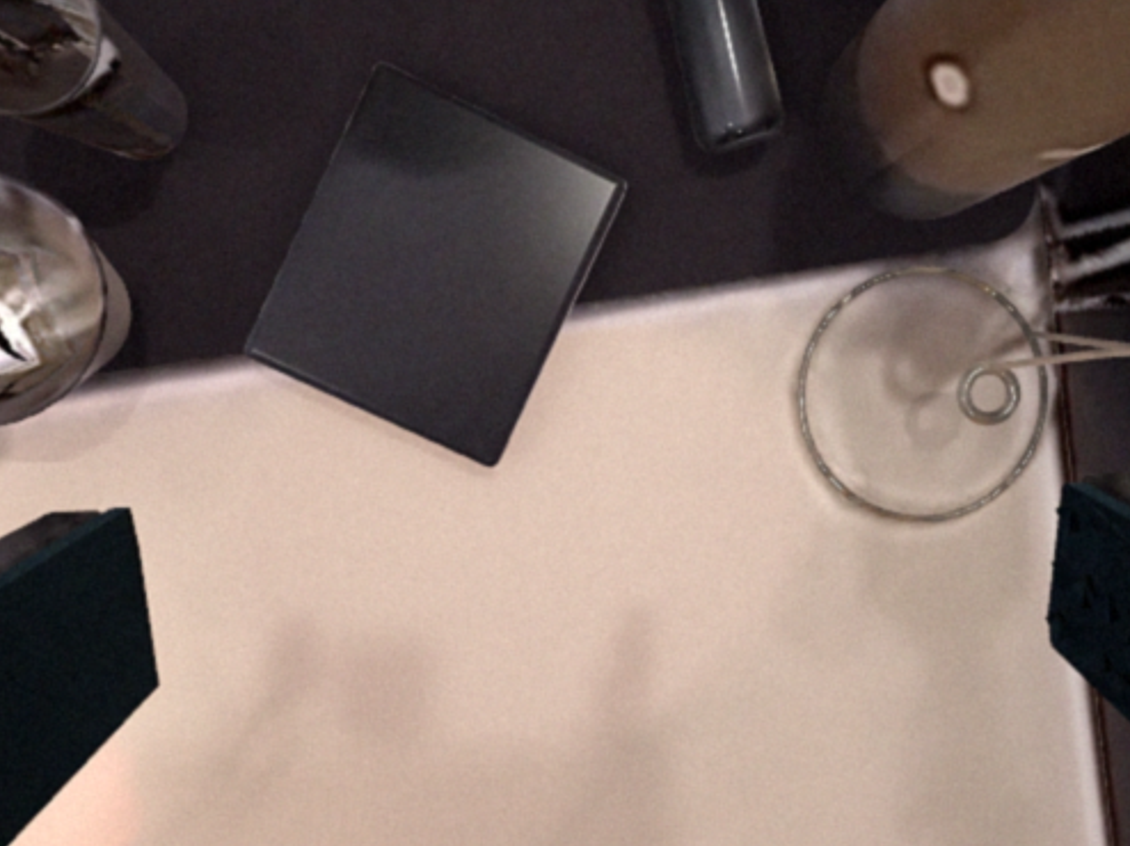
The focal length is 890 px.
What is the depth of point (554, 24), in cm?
29.6
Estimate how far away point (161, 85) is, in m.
0.266
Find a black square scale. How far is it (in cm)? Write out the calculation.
Location: (456, 216)
Edges: (368, 413), (503, 121)
Span in the image = √((503 − 368)² + (413 − 121)²) = 322 px
Actual span ≈ 10.1 cm
Depth = focal length × actual span / span in the image = 890 × 10.1 / 322 = 27.9 cm
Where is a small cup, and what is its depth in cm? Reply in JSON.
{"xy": [49, 26], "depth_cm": 24.9}
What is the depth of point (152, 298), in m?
0.291
